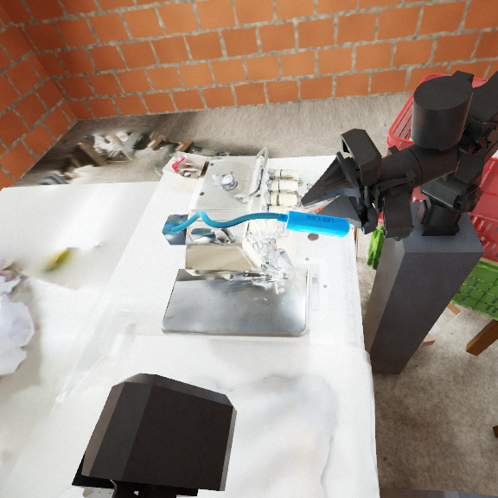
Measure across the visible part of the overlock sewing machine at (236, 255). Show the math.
True span ≈ 28.1 cm
Edges: (236, 339), (237, 156)
Span in the image = √((237 − 236)² + (339 − 156)²) = 183 px
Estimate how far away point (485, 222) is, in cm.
72.1
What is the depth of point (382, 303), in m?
0.79
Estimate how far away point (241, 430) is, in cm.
40.0
